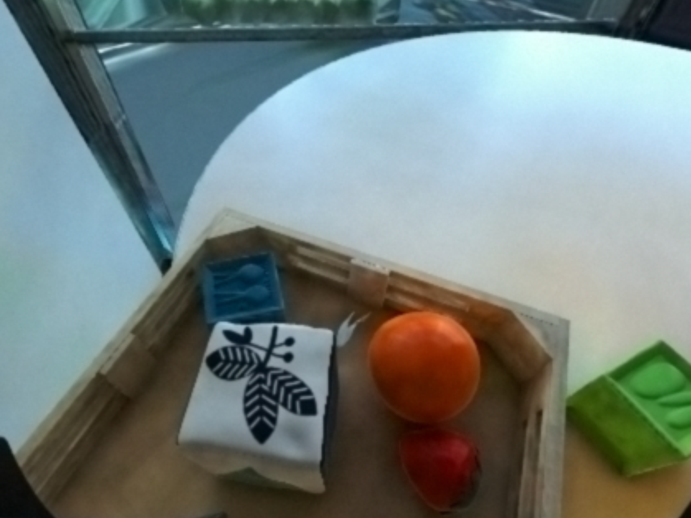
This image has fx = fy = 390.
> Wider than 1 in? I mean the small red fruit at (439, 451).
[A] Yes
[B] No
[A]
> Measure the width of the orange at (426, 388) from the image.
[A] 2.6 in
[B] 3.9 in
[A]
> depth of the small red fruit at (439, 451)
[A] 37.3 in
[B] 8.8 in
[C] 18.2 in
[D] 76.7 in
[B]
